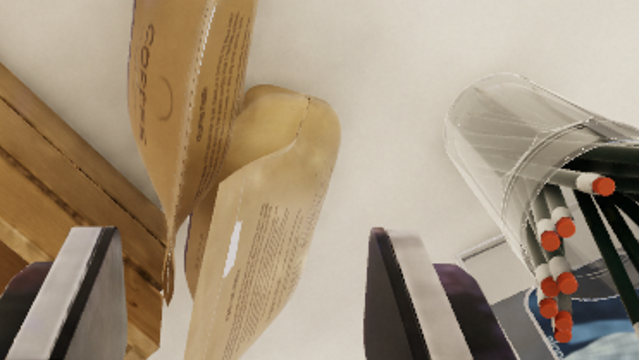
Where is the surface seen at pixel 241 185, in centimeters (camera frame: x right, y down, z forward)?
(-2.9, 0.2, 28.3)

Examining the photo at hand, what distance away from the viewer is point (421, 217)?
0.489m

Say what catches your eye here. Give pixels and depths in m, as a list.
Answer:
- brown paper bag (271,157): 0.311 m
- clear pencil holder (524,142): 0.363 m

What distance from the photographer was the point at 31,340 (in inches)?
3.25

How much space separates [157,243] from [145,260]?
30 millimetres

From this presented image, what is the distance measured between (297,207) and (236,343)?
6.8 cm

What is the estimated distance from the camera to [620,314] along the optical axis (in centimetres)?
43.6

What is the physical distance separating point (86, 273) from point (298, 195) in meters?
0.249

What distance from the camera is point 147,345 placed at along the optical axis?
1.097ft

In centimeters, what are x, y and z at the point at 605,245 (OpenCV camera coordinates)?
(13.2, 3.1, 36.7)

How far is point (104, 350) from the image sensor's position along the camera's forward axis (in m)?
0.101

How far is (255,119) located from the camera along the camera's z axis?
38.5 centimetres

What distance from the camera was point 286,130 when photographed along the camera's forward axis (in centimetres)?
36.7

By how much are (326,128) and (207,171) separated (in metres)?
0.107

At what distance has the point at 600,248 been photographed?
369 millimetres
